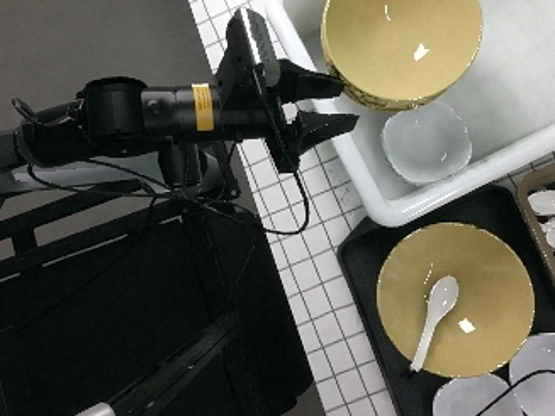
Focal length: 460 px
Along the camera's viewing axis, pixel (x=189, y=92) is forty-two centimetres out.
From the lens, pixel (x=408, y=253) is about seventy-two centimetres away.
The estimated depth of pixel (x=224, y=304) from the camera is eighty-five centimetres.
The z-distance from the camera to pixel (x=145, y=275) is eighty-seven centimetres.
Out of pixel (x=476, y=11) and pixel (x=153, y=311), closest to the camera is pixel (x=476, y=11).
